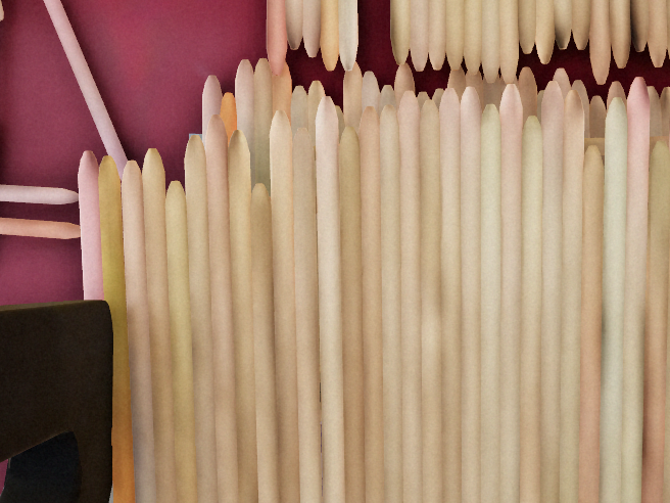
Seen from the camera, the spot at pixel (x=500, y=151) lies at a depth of 0.09m.
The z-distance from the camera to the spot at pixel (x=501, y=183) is 0.09m.
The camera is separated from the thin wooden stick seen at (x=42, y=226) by 0.10m.
